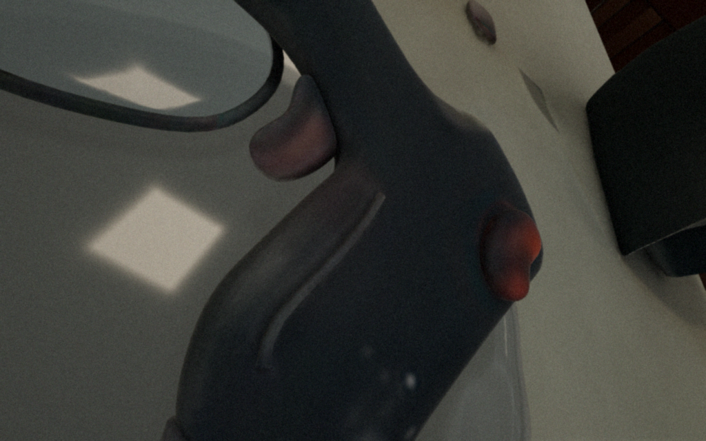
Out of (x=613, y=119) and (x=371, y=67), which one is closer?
(x=371, y=67)

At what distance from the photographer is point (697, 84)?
173 mm

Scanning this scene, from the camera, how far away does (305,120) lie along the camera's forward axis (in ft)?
0.220

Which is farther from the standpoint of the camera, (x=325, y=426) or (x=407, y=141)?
(x=407, y=141)

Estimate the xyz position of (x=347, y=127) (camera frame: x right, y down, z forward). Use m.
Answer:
(-0.001, -0.021, 0.066)

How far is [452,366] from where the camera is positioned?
0.170 ft

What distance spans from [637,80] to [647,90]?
24 mm

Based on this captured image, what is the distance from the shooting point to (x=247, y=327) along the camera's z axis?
0.039m

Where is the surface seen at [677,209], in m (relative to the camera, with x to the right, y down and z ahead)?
(0.170, -0.006, 0.151)

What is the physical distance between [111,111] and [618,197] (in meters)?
0.258

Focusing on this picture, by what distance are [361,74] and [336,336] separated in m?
0.056

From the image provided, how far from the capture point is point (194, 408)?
3.6 cm

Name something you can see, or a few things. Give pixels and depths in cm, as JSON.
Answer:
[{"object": "dark glue gun", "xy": [374, 353], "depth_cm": 4.5}]

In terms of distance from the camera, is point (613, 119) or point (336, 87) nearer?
point (336, 87)

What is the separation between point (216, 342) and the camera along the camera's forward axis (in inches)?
1.53

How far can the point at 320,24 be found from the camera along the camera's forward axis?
0.069m

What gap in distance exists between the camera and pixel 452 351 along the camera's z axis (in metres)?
0.052

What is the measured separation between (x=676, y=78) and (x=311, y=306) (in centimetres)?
28.1
